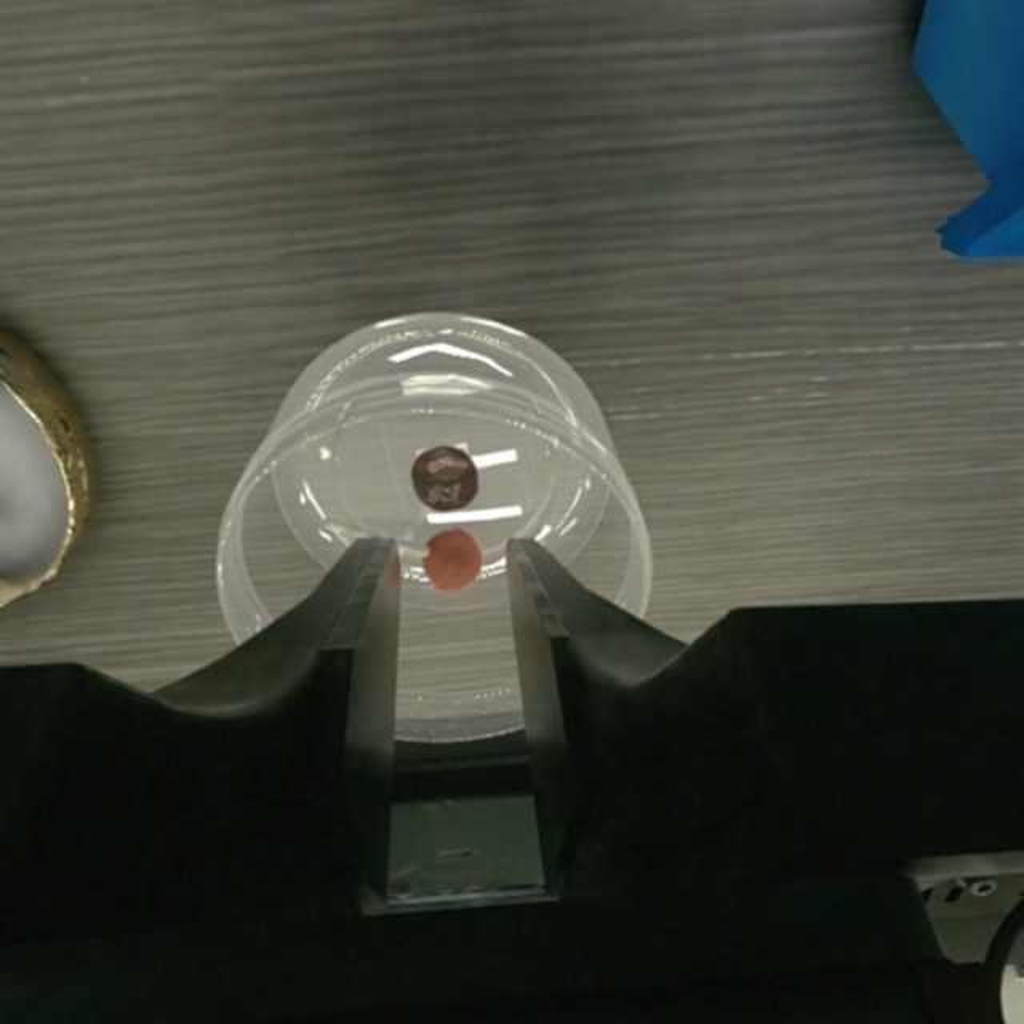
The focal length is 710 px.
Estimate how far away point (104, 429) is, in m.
0.169
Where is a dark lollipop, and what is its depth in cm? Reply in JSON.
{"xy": [437, 476], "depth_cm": 15.9}
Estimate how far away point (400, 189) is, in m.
0.143
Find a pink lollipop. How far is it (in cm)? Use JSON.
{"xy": [445, 552], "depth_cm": 17.3}
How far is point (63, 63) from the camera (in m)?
0.129
